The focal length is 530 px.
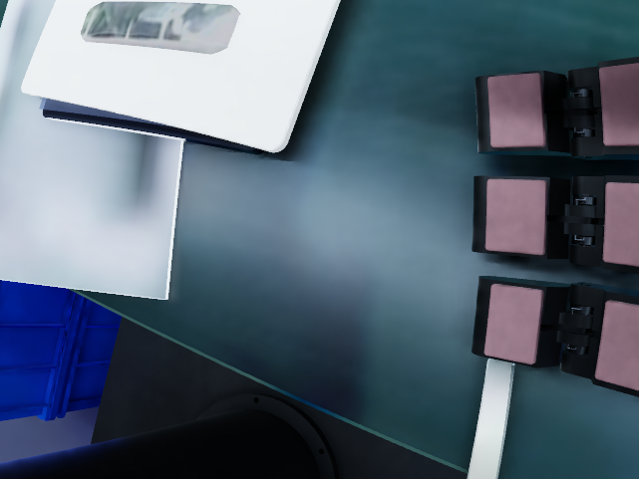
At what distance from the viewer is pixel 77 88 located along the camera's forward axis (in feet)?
0.871

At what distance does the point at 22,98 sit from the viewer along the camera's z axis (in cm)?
31.0

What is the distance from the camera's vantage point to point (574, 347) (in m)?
0.155

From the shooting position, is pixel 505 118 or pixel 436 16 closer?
pixel 505 118

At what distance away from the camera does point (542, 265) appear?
18.0cm

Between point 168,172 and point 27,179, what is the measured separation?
0.119 metres

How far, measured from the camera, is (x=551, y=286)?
157 mm

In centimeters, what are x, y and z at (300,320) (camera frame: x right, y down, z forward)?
(-0.8, 3.3, 21.3)

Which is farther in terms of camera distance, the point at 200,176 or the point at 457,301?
the point at 200,176

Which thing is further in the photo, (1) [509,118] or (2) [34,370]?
(2) [34,370]

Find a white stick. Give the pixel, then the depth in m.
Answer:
(489, 424), 0.174 m

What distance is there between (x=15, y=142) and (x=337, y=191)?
9.07 inches

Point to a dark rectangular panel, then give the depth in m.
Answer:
(73, 117), 0.273 m

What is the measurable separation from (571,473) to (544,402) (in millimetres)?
29

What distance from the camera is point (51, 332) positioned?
3.061ft

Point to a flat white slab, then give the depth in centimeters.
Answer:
[154,37], 24.3 centimeters

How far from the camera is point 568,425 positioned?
167 millimetres

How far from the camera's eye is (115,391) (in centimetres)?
66.2

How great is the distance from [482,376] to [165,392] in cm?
53.4

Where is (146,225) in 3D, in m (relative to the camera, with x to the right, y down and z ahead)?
(-0.085, -0.008, 0.249)
